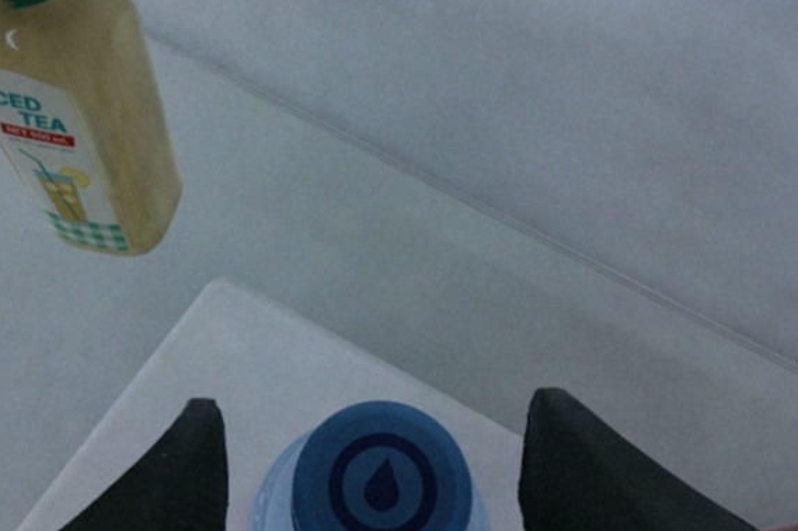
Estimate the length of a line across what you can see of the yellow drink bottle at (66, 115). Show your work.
Real size ≈ 7.1 cm
Opposite edges: (1, 149), (154, 70)
Apparent size = sqrt((154 - 1)^2 + (149 - 70)^2) = 172 px
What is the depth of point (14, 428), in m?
0.43
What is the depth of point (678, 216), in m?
0.41
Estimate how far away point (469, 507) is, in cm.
11.6
